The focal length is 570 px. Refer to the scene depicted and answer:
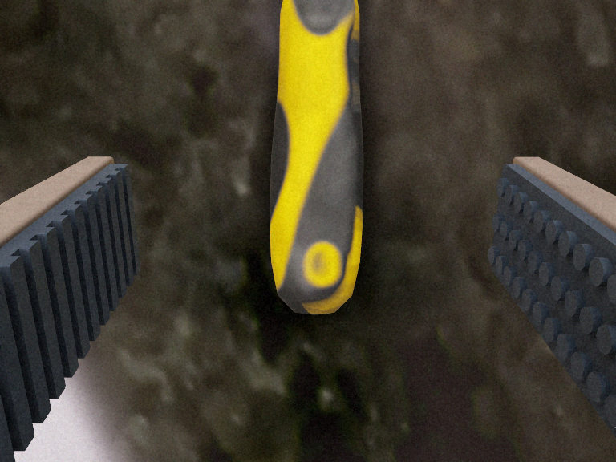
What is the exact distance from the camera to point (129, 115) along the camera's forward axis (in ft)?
0.48

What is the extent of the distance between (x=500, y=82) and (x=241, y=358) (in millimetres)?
99

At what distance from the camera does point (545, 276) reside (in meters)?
0.07

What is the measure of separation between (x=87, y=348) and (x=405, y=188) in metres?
0.10

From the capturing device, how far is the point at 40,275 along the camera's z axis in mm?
61

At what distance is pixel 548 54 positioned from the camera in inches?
5.83

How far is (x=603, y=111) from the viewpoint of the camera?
14.8 centimetres

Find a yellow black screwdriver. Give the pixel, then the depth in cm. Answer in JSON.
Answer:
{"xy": [315, 60], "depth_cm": 12.7}

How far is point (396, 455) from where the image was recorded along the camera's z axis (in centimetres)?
14.9

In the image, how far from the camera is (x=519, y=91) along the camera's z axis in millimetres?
148

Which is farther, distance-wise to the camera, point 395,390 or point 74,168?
point 395,390

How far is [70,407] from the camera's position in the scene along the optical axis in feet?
0.49

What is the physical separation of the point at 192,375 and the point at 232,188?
0.164 ft

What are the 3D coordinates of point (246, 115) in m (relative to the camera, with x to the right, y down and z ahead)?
(-0.016, -0.030, 0.148)

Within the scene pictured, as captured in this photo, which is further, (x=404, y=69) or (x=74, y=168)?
(x=404, y=69)

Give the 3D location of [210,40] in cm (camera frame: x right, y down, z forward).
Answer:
(-2.5, -5.0, 14.7)

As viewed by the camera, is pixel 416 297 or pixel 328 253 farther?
pixel 416 297
